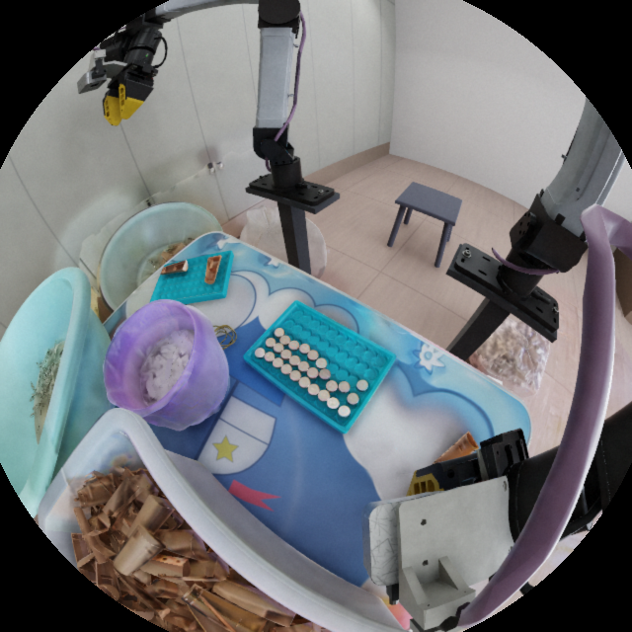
lens-to-spot at pixel x=362, y=378 distance (inches):
9
depth reading for the teal tray located at x=365, y=356 (inches):
10
the stool located at x=422, y=201 → the teal tray located at x=365, y=356 length (inches):
38
depth at the spot at pixel x=253, y=351 (inches):
10
viewer distance to the stool located at x=422, y=201 (inches):
36
